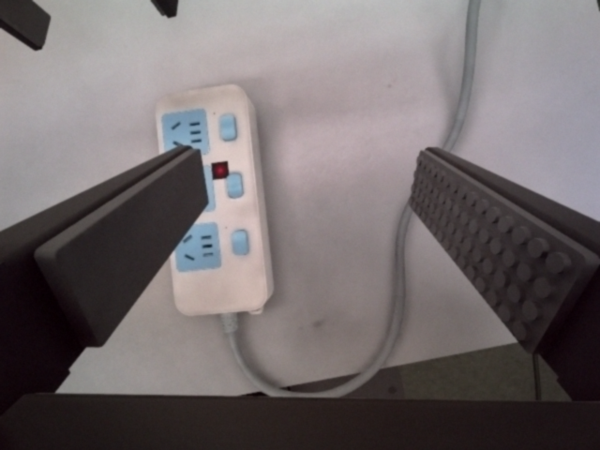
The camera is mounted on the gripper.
Operator check: point (233, 237) left or right of TCP?
Answer: Left, no doubt.
Please tell me how far I should go up or down in the gripper's frame to center on point (233, 237).
Answer: 71 mm down relative to the gripper axis.
how far up or down should you move the gripper, in its own frame, to line up on point (179, 114)?
Answer: 6 mm up in the wrist view.
Vertical misalignment, gripper frame, to point (180, 97): how much and which way?
Answer: 17 mm up relative to the gripper axis.
Give the depth of point (179, 114) relative to the camera.
Answer: Estimated at 206 mm.
Tell me the along-axis distance from the gripper's tips to point (233, 237).
Answer: 66 mm along the approach axis.
How much left-right adjustment before the fingers are lined up with point (179, 114)?
Answer: Should be 93 mm to the left.
